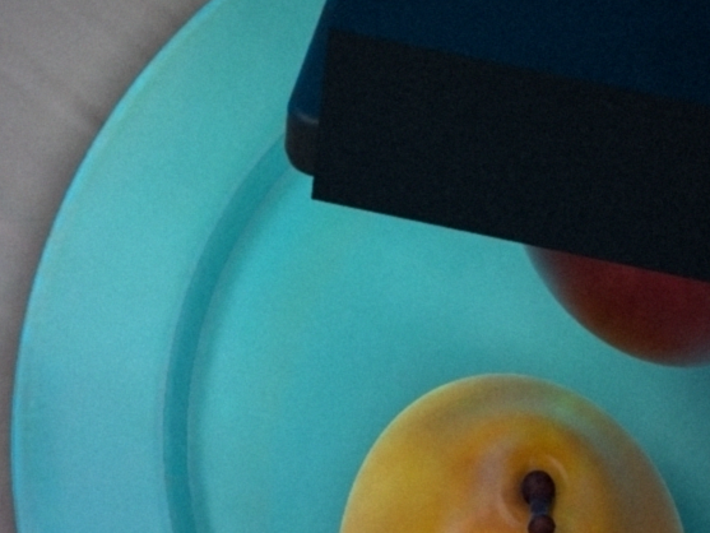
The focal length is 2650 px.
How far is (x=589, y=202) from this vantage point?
0.960 ft

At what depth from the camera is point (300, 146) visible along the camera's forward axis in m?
0.361

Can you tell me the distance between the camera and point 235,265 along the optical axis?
553mm

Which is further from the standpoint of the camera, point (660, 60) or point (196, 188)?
point (196, 188)

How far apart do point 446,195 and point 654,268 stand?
0.081 ft

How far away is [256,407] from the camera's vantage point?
0.546m

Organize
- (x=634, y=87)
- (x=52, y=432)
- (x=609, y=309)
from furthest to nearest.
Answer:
(x=52, y=432) > (x=609, y=309) > (x=634, y=87)

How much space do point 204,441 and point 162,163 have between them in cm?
5.8

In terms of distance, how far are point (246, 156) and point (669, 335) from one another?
0.134 meters

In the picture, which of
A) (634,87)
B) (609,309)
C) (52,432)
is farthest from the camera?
(52,432)

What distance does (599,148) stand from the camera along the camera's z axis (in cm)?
28.7

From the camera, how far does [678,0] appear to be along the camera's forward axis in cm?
29.3

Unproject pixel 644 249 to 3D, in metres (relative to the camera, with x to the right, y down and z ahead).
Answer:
(0.032, -0.002, 0.296)

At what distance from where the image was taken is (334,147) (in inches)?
11.62

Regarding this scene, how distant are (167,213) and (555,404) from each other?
0.106 m

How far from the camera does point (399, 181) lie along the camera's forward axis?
297 millimetres

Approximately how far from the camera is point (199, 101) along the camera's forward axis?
55.2cm

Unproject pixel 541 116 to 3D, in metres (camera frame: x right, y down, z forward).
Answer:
(0.020, -0.016, 0.286)

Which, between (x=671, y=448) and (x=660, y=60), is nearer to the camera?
(x=660, y=60)

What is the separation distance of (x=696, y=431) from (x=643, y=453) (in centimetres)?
5.2

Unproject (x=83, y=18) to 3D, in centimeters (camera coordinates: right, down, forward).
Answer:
(-5.9, -5.4, 57.2)

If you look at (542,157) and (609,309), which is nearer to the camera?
(542,157)
